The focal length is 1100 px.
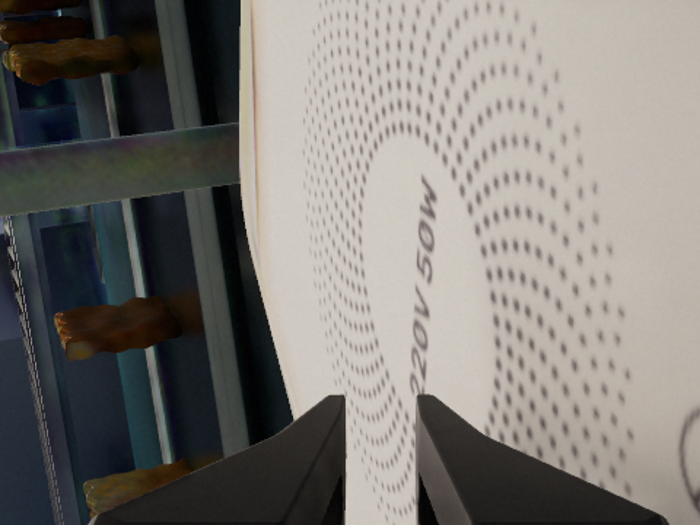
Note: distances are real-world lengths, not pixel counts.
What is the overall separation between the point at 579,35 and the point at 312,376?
0.557 feet

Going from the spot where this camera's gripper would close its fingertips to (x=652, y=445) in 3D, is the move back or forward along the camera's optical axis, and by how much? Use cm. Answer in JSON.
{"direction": "back", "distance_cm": 3.6}

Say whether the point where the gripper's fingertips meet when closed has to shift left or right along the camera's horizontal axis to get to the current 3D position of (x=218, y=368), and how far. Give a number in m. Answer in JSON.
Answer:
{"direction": "left", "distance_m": 0.112}

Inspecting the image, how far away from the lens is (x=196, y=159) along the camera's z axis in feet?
1.383

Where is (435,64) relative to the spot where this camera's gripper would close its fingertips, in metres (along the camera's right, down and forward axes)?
(0.010, -0.062, 0.009)

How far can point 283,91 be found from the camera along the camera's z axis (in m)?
0.278

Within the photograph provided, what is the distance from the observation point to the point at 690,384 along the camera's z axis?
0.133 metres

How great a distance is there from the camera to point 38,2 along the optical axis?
1.287 metres

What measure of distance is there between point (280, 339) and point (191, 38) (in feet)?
1.662

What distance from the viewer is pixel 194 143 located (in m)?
0.421

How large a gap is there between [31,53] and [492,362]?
983mm

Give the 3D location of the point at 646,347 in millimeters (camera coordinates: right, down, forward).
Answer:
(38, 11, 141)

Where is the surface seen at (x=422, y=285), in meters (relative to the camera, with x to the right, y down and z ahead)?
(0.014, 0.004, 0.211)

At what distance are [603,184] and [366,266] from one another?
10.1 cm

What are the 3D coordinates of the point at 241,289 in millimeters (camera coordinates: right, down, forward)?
(-80, 20, 813)

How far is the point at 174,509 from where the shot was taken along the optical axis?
108 millimetres

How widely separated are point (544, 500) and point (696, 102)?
0.048m

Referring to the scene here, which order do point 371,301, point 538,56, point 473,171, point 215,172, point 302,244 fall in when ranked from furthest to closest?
point 215,172 → point 302,244 → point 371,301 → point 473,171 → point 538,56

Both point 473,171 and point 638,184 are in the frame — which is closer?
point 638,184

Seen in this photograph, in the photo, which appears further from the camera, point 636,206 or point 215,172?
point 215,172

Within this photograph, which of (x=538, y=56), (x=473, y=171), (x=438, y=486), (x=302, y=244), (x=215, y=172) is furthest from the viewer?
(x=215, y=172)

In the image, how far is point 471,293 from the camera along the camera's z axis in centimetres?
19.0

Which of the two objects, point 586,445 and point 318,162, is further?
point 318,162

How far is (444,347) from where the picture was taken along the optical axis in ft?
0.675

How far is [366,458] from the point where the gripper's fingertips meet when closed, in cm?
8.6

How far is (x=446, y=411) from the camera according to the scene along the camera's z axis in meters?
0.159
